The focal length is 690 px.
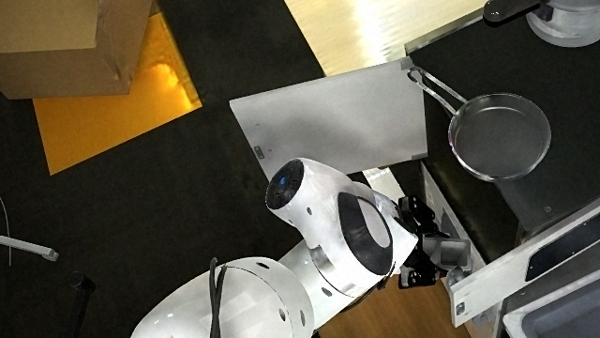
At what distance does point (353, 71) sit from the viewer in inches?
38.35

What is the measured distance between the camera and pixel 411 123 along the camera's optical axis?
1.101 metres

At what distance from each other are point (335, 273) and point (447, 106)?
0.264 meters

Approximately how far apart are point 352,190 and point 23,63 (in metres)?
2.013

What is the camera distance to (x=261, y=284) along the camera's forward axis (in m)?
0.563

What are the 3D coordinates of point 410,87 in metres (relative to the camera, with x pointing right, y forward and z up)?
(0.162, 1.017, 0.120)

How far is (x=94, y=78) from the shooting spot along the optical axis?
255.8 centimetres

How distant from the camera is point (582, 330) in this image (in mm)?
1158

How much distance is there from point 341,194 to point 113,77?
1.905 metres

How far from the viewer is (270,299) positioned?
1.822 ft

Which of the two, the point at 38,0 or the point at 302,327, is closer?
the point at 302,327

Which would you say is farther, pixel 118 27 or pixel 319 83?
pixel 118 27

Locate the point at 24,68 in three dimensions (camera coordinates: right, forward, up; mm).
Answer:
(-1013, 2539, 371)

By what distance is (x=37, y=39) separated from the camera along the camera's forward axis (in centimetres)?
245.0

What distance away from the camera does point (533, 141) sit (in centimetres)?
85.6

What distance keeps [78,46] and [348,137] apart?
1.597 meters

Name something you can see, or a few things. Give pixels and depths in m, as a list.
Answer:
- metal pan [501, 144]: 0.864 m
- pot [570, 25]: 0.869 m

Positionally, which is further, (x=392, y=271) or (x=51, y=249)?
(x=51, y=249)
